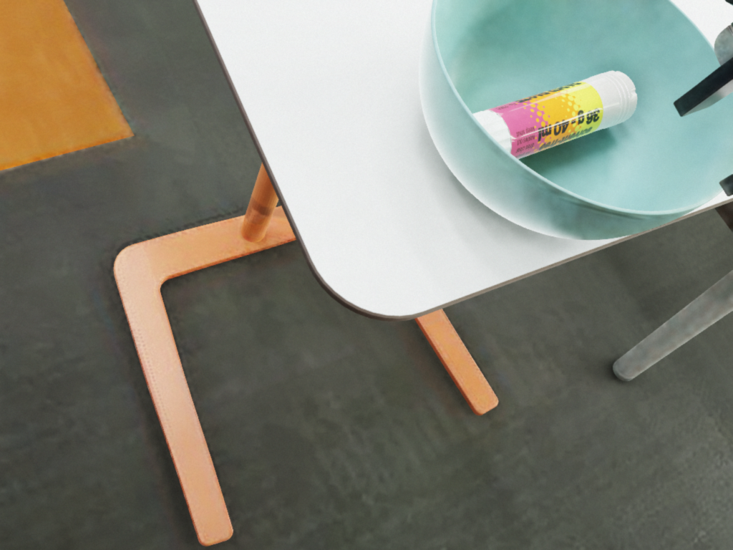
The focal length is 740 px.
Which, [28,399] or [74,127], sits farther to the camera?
[74,127]

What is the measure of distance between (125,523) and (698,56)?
29.71 inches

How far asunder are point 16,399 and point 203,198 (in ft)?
1.208

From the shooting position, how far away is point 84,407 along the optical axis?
0.886 m

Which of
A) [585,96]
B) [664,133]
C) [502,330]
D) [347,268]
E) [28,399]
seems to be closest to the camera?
[347,268]

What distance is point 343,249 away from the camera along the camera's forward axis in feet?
1.150

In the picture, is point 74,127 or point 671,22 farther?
point 74,127

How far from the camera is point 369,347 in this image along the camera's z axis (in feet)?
3.397

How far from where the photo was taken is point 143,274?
38.31 inches

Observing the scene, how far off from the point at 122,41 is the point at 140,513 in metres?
0.712

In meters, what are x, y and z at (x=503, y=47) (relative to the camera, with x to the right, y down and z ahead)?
(0.080, -0.133, 0.430)

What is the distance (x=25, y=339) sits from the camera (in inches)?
35.48

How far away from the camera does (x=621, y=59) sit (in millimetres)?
430

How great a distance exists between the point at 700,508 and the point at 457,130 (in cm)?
96.4

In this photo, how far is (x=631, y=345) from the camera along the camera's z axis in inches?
46.27

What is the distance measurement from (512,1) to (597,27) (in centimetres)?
5.4

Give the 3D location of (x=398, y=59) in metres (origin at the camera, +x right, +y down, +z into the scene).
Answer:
(0.018, -0.122, 0.417)

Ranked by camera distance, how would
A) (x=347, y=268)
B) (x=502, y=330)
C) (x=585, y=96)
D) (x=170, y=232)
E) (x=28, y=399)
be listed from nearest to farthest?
(x=347, y=268), (x=585, y=96), (x=28, y=399), (x=170, y=232), (x=502, y=330)

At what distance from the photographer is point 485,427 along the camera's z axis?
40.72 inches

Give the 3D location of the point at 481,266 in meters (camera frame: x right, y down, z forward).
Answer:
(0.058, -0.005, 0.370)

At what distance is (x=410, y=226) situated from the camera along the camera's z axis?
14.49 inches

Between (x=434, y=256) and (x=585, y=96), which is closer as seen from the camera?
(x=434, y=256)

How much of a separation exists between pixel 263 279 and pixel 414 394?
26.5 centimetres
